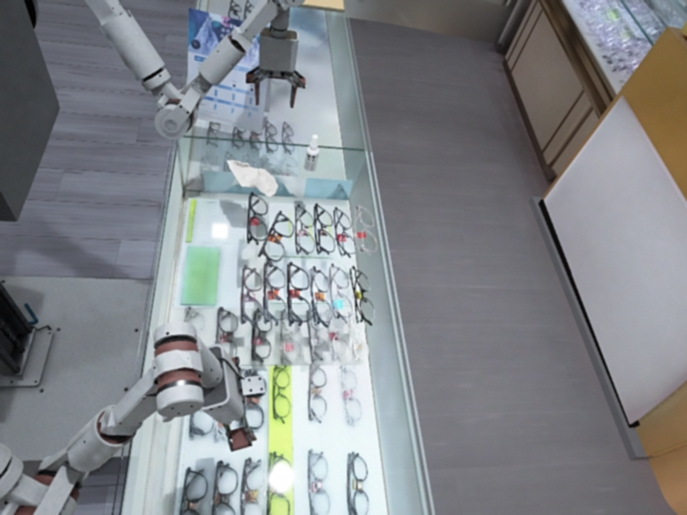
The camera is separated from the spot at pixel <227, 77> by 128.7 cm.
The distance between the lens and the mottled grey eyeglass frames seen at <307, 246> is 117.2 cm.
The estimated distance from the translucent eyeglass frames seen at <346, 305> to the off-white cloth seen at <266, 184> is 38.9 cm.
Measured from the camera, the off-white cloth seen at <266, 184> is 126.1 cm away.
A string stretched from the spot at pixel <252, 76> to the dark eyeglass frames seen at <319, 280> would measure 51.5 cm.
